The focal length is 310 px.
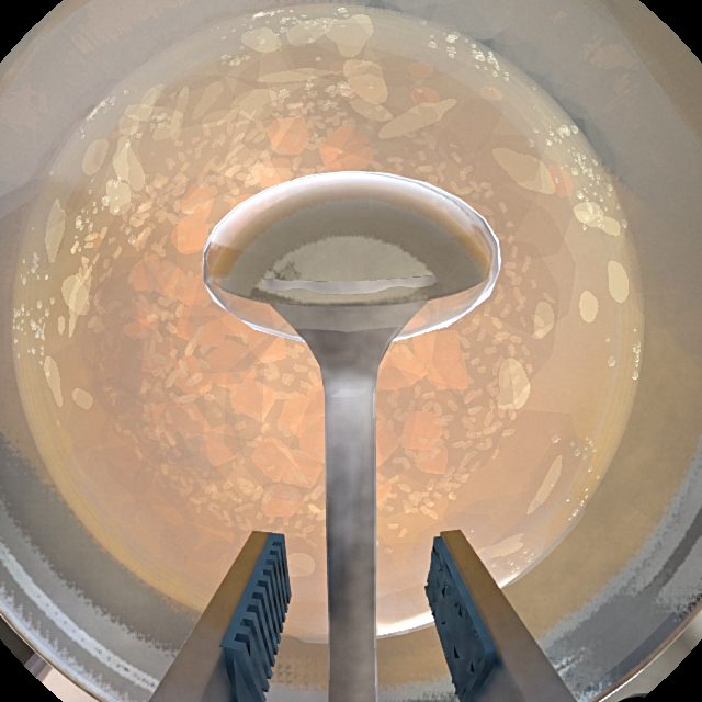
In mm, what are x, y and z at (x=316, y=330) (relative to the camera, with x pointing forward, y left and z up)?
(70, 8, 5)

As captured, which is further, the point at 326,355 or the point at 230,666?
the point at 326,355

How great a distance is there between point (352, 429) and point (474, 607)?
48 mm

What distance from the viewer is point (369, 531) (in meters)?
0.07

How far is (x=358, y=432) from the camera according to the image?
70 mm

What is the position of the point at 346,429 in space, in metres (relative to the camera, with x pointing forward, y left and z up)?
(0.070, 0.001, -0.018)

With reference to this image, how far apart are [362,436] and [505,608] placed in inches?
1.95

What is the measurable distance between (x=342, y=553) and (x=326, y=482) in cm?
1.9

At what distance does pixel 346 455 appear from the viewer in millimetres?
69

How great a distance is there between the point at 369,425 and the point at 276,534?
0.129 feet

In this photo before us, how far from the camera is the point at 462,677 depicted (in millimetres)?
34

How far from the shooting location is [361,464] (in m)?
0.07

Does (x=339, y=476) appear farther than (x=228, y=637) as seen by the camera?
Yes

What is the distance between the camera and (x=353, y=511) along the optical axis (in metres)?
0.07

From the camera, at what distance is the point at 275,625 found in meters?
0.05

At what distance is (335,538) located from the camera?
0.07 m
